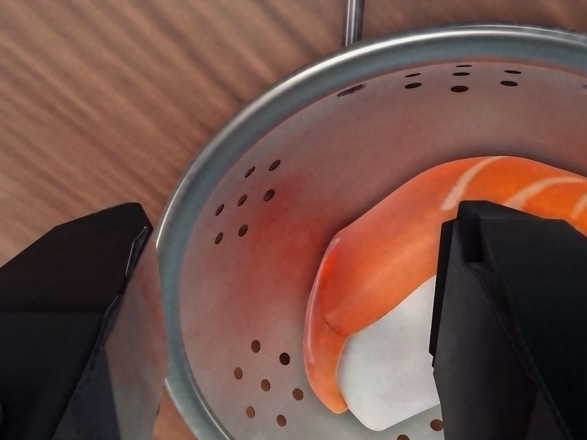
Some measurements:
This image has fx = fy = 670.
Weighing the point at (332, 83) against the point at (307, 157) for camera distance, the nearer is the point at (332, 83).
In camera coordinates, the point at (230, 411) has a depth of 12.1 cm.
The actual distance between the point at (327, 208) and the point at (307, 157) is close to 1.4 cm.
The camera sees the point at (458, 359) at a depth of 6.8 cm.
The distance between the lens and the point at (505, 175) is 10.0 cm.
The point at (327, 208) is at a depth of 12.5 cm.
As far as I can tell, the point at (189, 394) is 11.4 cm from the camera.
In the real scene, the point at (505, 175) and the point at (332, 83) are separated by 3.2 cm, point to point.
